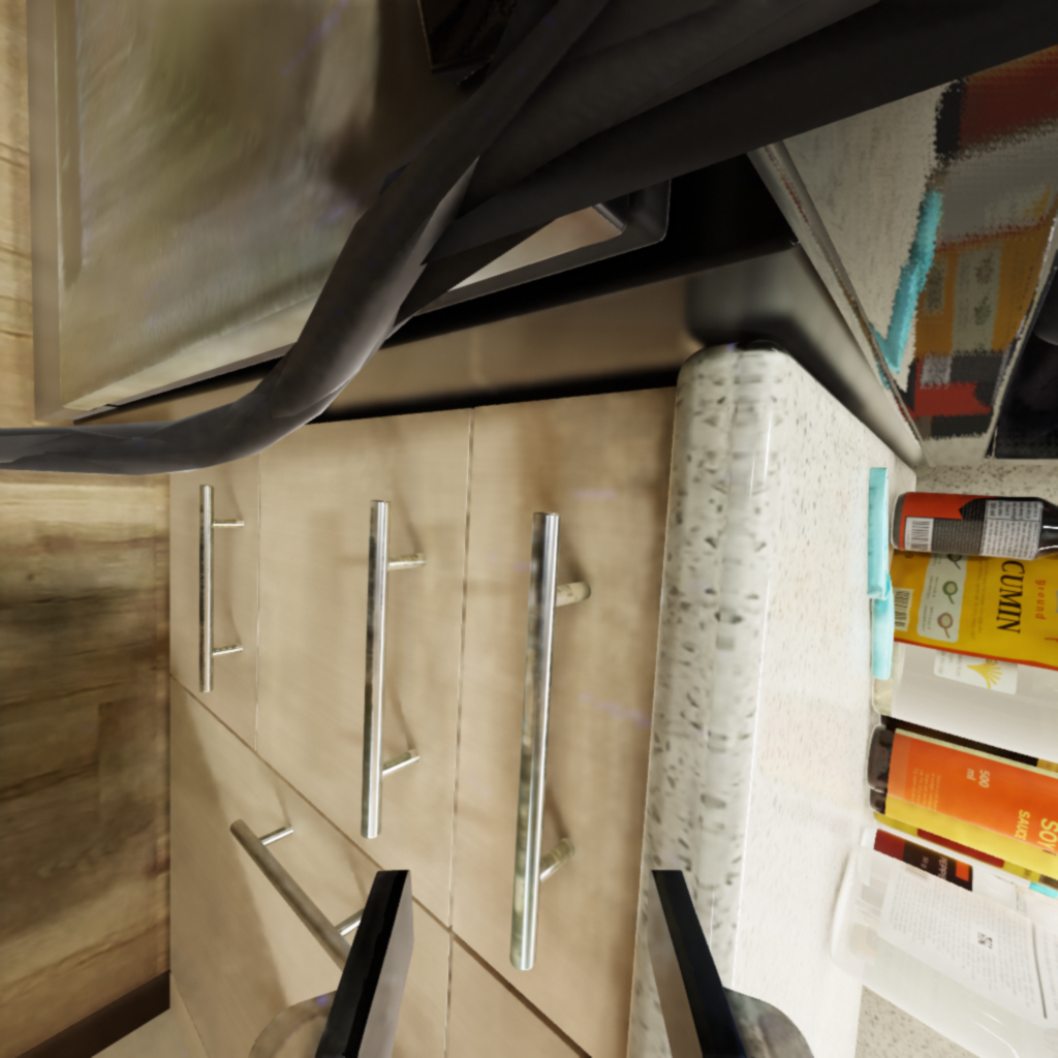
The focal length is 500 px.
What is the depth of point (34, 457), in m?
0.075
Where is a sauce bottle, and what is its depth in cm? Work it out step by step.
Position in the image: (987, 779)
Edges: (956, 818), (979, 751)
Size in pixels = sqrt((979 - 956)**2 + (818 - 751)**2) = 71 px
Physical size ~ 5.8 cm
Distance = focal length * physical size / size in pixels = 500 * 5.8 / 71 = 40.8 cm
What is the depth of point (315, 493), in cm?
40.6
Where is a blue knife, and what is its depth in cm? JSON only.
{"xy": [884, 597], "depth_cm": 35.2}
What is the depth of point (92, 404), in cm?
42.7
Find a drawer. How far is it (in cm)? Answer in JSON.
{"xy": [218, 537], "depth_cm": 55.1}
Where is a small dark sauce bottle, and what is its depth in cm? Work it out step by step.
Position in the image: (954, 527)
Edges: (973, 555), (976, 494)
Size in pixels = sqrt((976 - 973)**2 + (555 - 494)**2) = 61 px
Physical size ~ 4.9 cm
Distance = focal length * physical size / size in pixels = 500 * 4.9 / 61 = 40.2 cm
